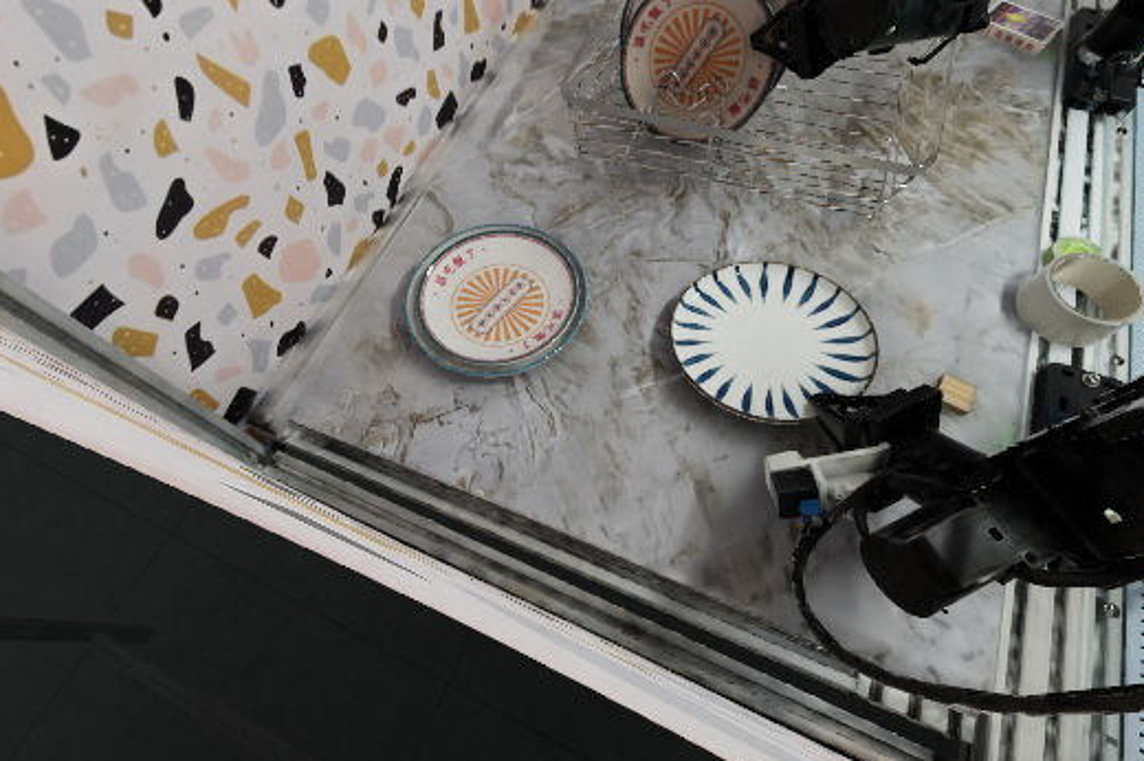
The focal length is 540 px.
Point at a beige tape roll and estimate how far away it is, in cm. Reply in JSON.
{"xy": [1057, 322], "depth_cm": 54.2}
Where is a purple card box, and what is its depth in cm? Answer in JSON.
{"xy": [1024, 25], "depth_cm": 74.4}
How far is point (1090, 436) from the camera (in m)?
0.295
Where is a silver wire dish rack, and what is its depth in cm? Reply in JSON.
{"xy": [610, 108], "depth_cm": 60.3}
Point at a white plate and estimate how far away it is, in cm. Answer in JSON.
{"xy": [529, 291], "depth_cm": 61.9}
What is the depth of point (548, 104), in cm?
77.5
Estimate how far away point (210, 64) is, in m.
0.440
